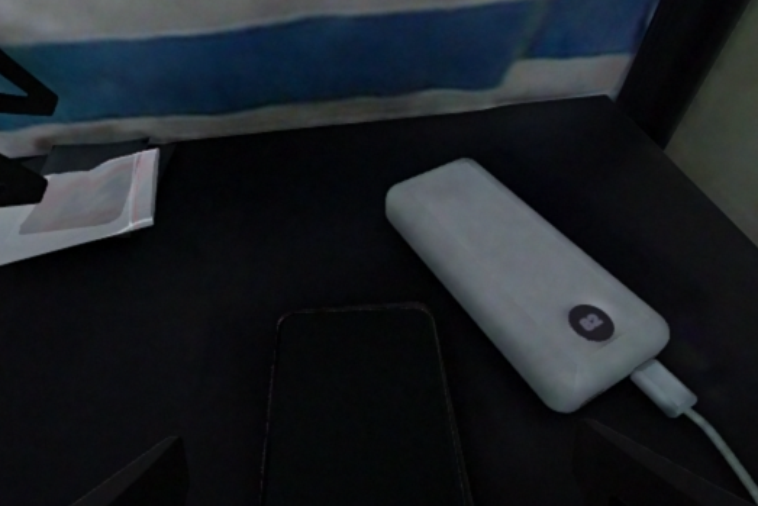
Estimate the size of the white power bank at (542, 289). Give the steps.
Physical size ≈ 14.3 cm
Edges: (438, 168), (620, 380)
Size in the image = √((620 - 438)² + (380 - 168)²) = 279 px
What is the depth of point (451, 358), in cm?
22.6
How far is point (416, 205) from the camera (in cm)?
25.8
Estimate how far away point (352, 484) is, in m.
0.169
